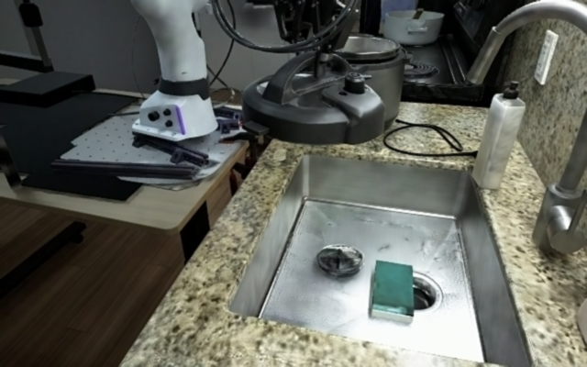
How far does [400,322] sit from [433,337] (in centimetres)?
5.9

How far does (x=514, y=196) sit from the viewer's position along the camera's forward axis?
0.772 meters

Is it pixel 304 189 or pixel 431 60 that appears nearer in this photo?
pixel 304 189

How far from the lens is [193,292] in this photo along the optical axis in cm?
56.2

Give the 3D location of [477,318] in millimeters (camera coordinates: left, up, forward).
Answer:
(-328, -241, 701)

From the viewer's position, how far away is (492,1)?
1.058m

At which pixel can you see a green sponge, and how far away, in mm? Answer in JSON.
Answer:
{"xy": [385, 286], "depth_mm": 738}

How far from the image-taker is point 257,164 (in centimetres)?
88.8

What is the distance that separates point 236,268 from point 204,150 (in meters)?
0.518

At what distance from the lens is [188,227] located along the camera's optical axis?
0.990 metres

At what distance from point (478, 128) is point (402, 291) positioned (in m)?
0.561

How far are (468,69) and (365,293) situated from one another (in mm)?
907

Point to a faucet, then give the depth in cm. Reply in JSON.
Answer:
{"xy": [561, 230], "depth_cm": 55.3}

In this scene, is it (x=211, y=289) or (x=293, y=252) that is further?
(x=293, y=252)

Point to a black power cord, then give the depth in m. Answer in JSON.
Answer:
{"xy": [422, 154], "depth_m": 0.915}

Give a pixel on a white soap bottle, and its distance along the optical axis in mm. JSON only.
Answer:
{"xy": [495, 129], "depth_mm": 736}

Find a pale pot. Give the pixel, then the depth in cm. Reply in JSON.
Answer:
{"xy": [409, 33], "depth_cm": 160.3}

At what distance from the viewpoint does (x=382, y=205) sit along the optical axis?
3.265 ft

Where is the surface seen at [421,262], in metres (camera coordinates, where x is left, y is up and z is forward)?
(-0.273, -0.169, 0.840)

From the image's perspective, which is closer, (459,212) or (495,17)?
(459,212)

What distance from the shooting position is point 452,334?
0.682 meters

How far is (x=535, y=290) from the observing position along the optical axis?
0.562m
